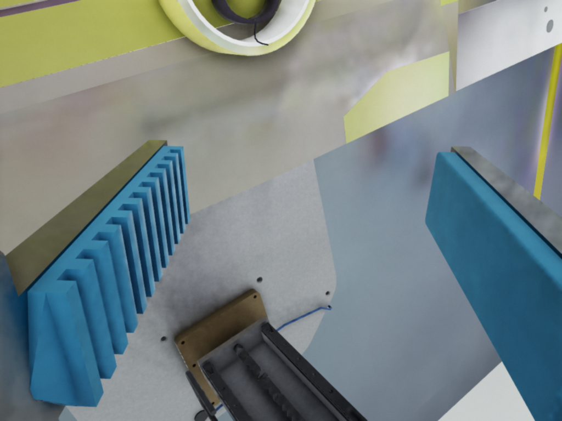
In this photo, does the yellow tape roll seen at column 183, row 18 lie less than 37 cm from the point the shot was taken from? Reply YES or NO.
YES
In this photo, does the black ring seen at column 264, row 16 lie less than 50 cm from the point the shot was taken from? Reply YES or NO.
YES
In this photo, does the spot at pixel column 166, row 87 lie less than 50 cm from the point the shot was taken from? Reply YES or NO.
YES
